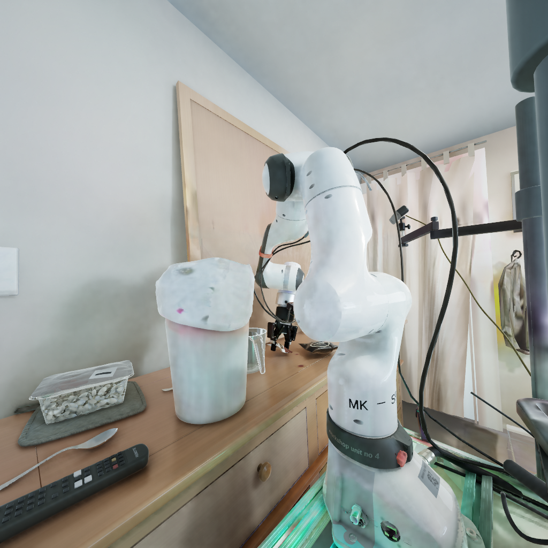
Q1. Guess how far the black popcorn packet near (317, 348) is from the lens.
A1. Around 814 mm.

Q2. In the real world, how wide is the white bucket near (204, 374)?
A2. Maybe 164 mm.

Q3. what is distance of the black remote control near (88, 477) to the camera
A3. The black remote control near (88, 477) sits about 314 mm away.

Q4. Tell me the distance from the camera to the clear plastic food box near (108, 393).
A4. That's 521 mm.

